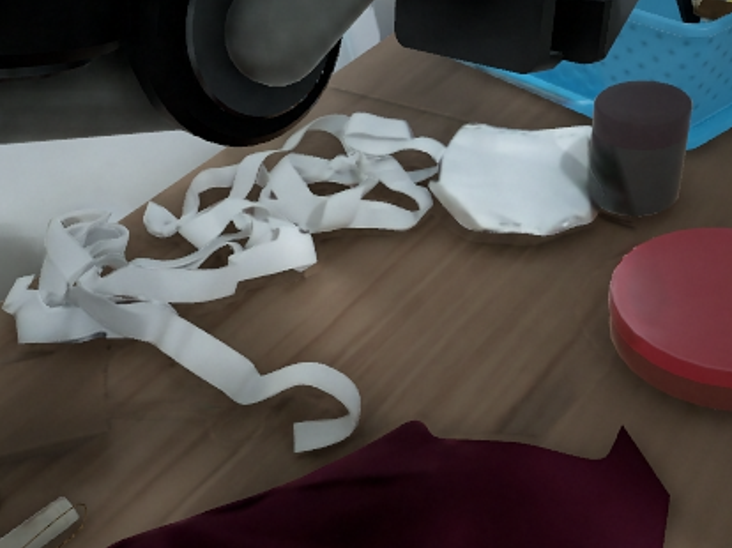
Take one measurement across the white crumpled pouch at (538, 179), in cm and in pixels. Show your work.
Real size ≈ 9.4 cm
Endpoints: (438, 176), (597, 181)
Apparent size = √((597 - 438)² + (181 - 176)²) = 159 px
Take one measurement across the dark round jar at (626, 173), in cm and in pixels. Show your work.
Real size ≈ 5.1 cm
Endpoints: (592, 172), (682, 177)
Apparent size = √((682 - 592)² + (177 - 172)²) = 90 px
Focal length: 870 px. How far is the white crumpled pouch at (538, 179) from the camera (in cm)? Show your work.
Distance from the camera = focal length × real size / apparent size = 870 × 9.4 / 159 = 51.4 cm
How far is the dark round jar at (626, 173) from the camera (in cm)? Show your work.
Distance from the camera = focal length × real size / apparent size = 870 × 5.1 / 90 = 49.3 cm
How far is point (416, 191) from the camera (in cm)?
53.5
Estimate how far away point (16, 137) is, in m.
0.194
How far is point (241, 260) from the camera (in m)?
0.484
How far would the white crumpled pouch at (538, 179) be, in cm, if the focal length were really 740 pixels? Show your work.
Distance from the camera = focal length × real size / apparent size = 740 × 9.4 / 159 = 43.7 cm
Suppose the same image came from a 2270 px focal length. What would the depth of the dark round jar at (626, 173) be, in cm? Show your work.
Distance from the camera = focal length × real size / apparent size = 2270 × 5.1 / 90 = 128.6 cm
